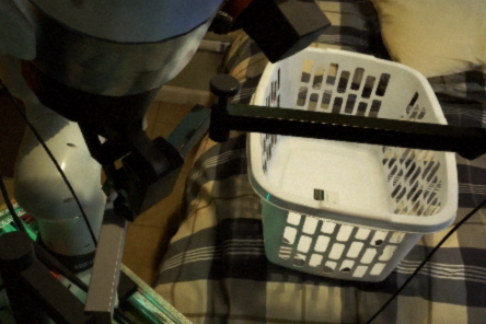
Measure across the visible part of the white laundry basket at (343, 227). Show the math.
True size: about 35.0 cm
Edge pixels: (260, 202), (454, 221)
Size in the image = sqrt((454 - 260)^2 + (221 - 202)^2) = 195 px
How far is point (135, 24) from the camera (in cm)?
18.3
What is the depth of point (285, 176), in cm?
140.9
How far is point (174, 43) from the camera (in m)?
0.20
